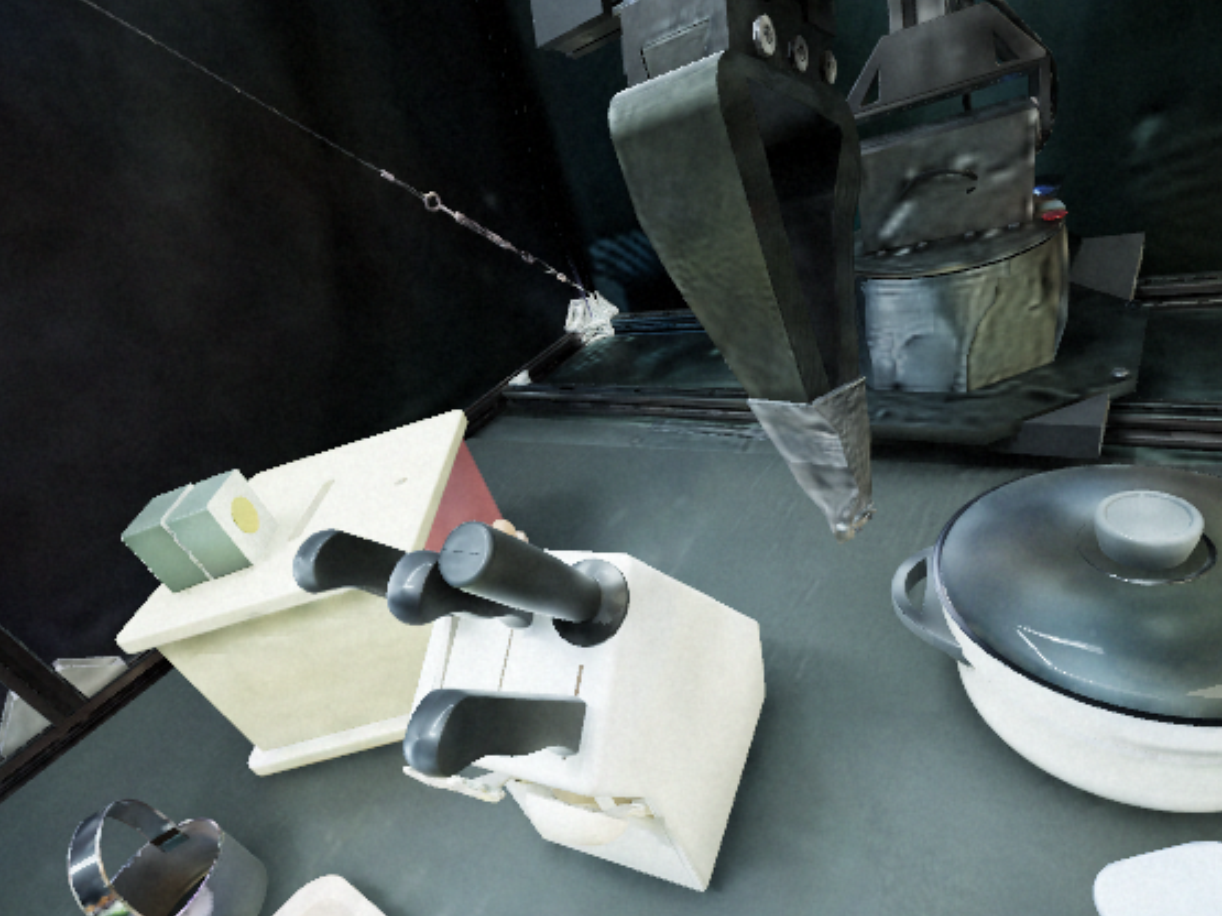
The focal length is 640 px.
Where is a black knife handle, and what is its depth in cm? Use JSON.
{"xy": [375, 569], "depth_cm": 17.7}
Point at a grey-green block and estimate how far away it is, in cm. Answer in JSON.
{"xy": [201, 522], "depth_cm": 29.3}
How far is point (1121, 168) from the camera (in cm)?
48.5
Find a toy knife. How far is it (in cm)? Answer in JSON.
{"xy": [434, 743], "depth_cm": 12.7}
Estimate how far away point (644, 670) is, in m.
0.191
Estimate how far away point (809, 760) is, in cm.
26.3
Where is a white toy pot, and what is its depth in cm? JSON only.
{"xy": [1137, 756], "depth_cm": 19.7}
